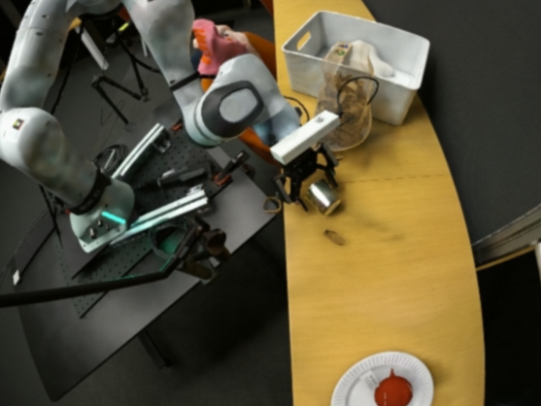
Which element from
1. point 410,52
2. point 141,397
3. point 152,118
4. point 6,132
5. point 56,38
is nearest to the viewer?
point 6,132

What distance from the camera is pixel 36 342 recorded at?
0.550m

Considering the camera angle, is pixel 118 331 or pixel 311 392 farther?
pixel 118 331

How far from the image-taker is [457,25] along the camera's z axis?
0.457 metres

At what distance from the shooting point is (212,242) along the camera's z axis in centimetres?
38.3

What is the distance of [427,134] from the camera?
639 mm

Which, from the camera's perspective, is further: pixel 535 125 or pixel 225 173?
pixel 225 173

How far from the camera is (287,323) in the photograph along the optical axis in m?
1.181

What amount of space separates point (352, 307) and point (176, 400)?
48.38 inches

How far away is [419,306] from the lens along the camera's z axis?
477mm

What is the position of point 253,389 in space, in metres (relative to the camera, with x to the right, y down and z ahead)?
(-0.092, 0.922, 1.065)

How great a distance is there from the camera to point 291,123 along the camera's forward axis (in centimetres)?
47.1

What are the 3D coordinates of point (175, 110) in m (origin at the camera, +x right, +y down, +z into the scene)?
(-0.327, -0.313, 0.815)

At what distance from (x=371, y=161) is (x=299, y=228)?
25.6 centimetres

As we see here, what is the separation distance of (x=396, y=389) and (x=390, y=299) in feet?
0.648

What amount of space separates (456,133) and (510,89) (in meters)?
0.259

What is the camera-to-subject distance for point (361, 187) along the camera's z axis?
1.992 ft
